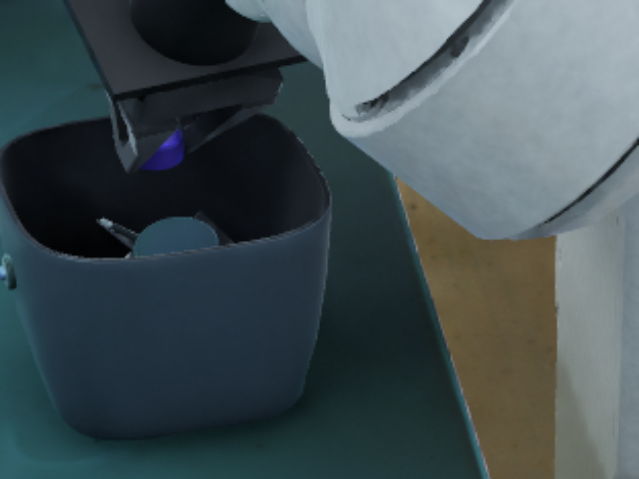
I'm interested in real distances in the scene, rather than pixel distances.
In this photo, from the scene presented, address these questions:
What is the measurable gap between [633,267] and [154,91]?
23.9 centimetres

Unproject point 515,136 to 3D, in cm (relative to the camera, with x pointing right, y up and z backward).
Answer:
(5.5, 2.9, -102.5)

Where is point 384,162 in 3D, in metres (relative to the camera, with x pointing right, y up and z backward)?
(0.019, 0.022, -1.059)

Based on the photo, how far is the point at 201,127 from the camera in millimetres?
1631

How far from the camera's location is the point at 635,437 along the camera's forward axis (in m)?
1.669

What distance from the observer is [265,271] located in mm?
1583

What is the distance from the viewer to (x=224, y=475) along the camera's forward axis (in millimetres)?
1596

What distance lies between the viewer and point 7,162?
1662mm

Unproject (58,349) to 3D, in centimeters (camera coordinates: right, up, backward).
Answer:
(-11.5, -4.8, -159.5)

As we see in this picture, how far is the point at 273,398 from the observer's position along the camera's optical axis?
1628mm

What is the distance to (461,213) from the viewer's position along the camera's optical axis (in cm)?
106.0

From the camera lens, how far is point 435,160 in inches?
40.90

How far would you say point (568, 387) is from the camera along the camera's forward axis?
1809 millimetres
